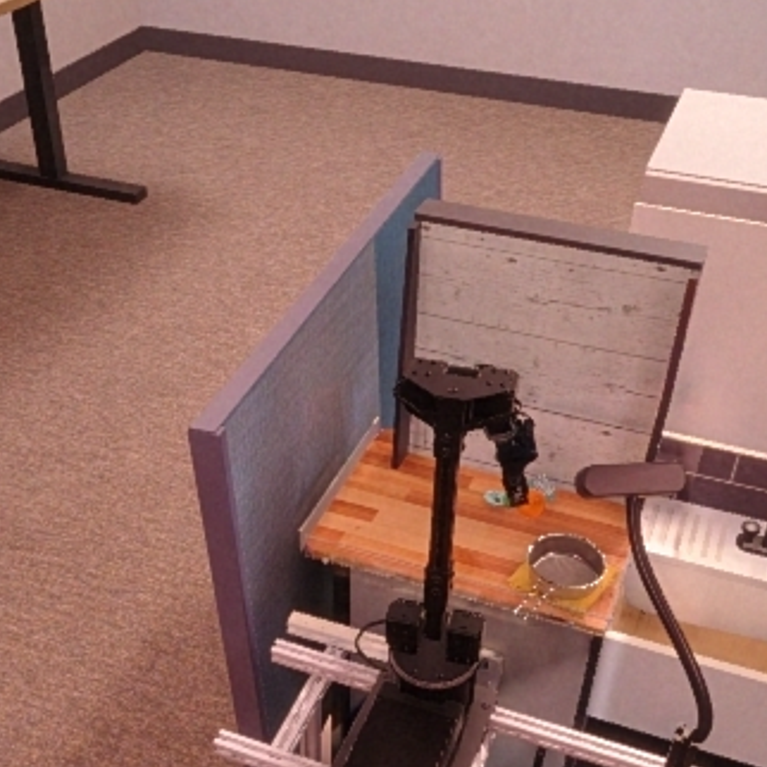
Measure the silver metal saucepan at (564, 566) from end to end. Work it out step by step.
True size ~ 9.4 cm
Edge pixels: (528, 566), (607, 566)
Apparent size = 607 - 528 = 79 px
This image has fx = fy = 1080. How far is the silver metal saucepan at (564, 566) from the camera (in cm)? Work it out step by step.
Distance from the camera = focal length * true size / apparent size = 1080 * 9.4 / 79 = 128.5 cm
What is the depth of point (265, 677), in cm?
143.1
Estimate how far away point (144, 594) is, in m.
2.063
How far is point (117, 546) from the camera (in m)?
2.168
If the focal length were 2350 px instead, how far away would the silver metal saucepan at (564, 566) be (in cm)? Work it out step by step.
Distance from the camera = focal length * true size / apparent size = 2350 * 9.4 / 79 = 279.6 cm
